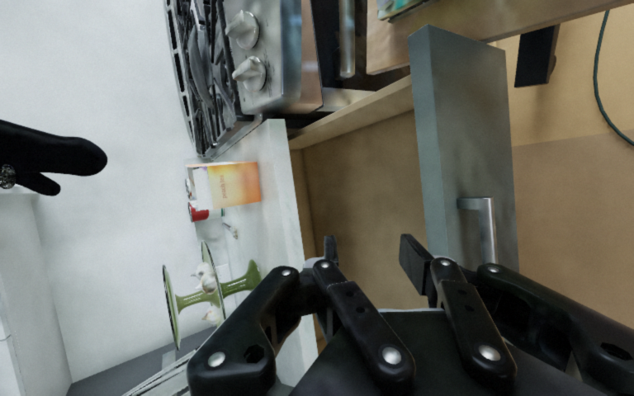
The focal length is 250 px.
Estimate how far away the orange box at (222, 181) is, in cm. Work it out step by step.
Real size ≈ 9.3 cm
Edges: (221, 162), (225, 207)
Apparent size = √((225 − 221)² + (207 − 162)²) = 45 px
Distance = focal length × real size / apparent size = 250 × 9.3 / 45 = 51.7 cm
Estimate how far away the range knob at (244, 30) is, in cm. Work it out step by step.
Real size ≈ 5.2 cm
Edges: (236, 41), (256, 17)
Apparent size = √((256 − 236)² + (41 − 17)²) = 31 px
Distance = focal length × real size / apparent size = 250 × 5.2 / 31 = 41.9 cm
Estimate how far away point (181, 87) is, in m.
0.897
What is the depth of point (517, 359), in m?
0.071
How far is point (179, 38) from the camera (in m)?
0.864
